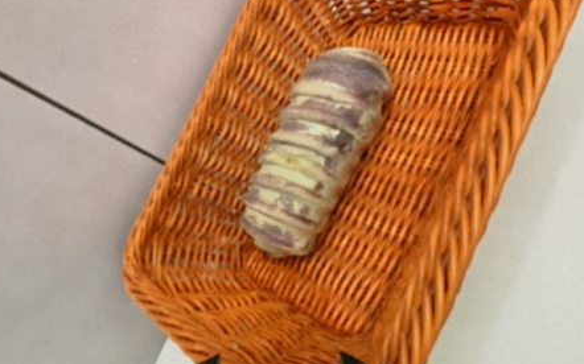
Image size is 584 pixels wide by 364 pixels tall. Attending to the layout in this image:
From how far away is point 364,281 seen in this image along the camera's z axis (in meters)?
0.216

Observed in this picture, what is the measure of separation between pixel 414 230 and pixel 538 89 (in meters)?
0.097

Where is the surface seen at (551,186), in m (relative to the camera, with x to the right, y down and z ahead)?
(0.139, 0.005, 0.198)

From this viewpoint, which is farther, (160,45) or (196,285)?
(160,45)

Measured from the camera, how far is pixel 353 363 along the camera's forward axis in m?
0.099

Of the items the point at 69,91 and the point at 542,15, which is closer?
the point at 542,15

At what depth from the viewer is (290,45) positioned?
11.07 inches

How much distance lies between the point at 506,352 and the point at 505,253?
0.052 metres

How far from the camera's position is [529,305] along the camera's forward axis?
7.06 inches

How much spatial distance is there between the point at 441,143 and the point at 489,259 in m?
0.075

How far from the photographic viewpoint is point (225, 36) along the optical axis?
283 millimetres

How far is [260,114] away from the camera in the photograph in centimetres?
27.0

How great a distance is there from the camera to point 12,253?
0.661 ft

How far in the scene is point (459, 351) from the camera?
7.29 inches

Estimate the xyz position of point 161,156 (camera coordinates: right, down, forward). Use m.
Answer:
(-0.104, -0.018, 0.277)

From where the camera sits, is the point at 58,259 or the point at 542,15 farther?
the point at 58,259

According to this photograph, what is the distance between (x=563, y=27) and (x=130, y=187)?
25.7 cm
